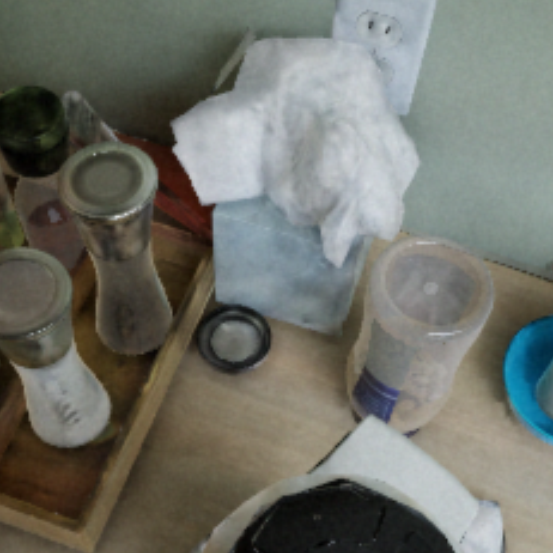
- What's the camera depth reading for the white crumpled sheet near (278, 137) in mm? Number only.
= 644
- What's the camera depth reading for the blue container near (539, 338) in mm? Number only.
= 746
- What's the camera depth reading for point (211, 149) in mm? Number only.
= 651
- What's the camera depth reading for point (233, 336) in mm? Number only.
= 752
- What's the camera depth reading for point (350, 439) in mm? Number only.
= 383
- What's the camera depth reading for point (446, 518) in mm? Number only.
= 372
